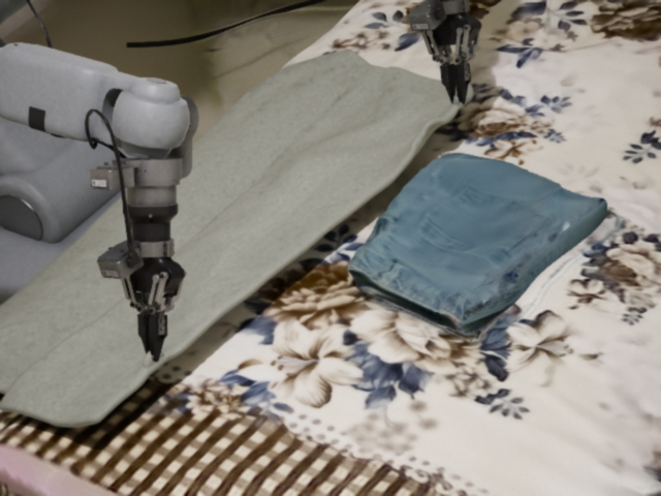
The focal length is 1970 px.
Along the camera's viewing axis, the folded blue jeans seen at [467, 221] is 9 feet out.
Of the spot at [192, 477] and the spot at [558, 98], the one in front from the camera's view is the spot at [192, 477].
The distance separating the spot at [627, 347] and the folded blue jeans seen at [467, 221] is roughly 1 foot.
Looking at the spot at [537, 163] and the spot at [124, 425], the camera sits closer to the spot at [124, 425].
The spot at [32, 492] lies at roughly 8 feet from the camera.
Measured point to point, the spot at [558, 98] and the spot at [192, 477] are 3 feet apart.
